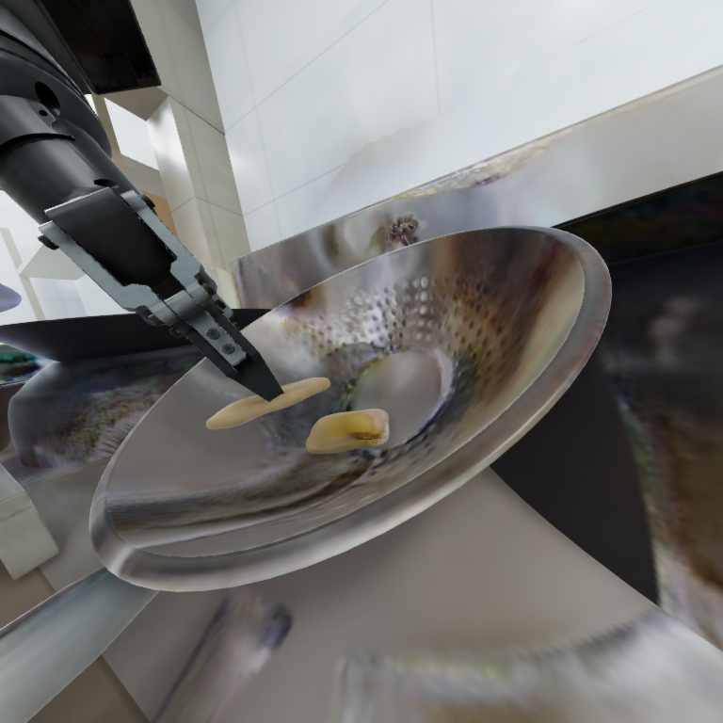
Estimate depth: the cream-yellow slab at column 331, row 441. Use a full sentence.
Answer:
Measured from the camera, the cream-yellow slab at column 331, row 441 is 0.184 metres away.
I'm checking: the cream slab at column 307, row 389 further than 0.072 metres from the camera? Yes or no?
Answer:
yes
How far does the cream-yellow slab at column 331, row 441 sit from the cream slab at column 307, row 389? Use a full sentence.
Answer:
Going straight from the cream slab at column 307, row 389 to the cream-yellow slab at column 331, row 441 covers 0.069 metres.
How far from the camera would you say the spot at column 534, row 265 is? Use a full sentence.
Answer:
The spot at column 534, row 265 lies at roughly 0.121 metres from the camera.
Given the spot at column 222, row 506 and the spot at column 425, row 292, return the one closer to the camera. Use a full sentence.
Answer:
Between the spot at column 222, row 506 and the spot at column 425, row 292, the one more in the foreground is the spot at column 222, row 506.
